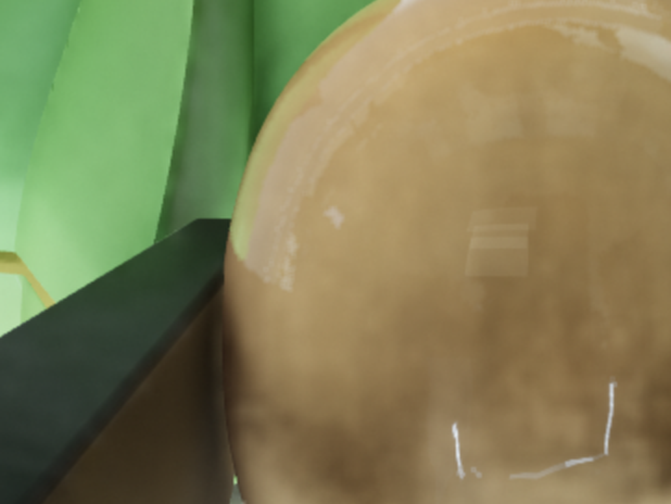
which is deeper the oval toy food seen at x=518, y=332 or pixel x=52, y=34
Pixel x=52, y=34
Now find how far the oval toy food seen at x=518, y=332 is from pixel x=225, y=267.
Roughly 2.5cm
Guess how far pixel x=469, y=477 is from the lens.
Roughly 7.9cm
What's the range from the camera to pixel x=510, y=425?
Roughly 7.8cm
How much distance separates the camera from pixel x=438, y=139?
Roughly 7.8cm
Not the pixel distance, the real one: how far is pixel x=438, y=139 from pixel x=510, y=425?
Roughly 1.6cm
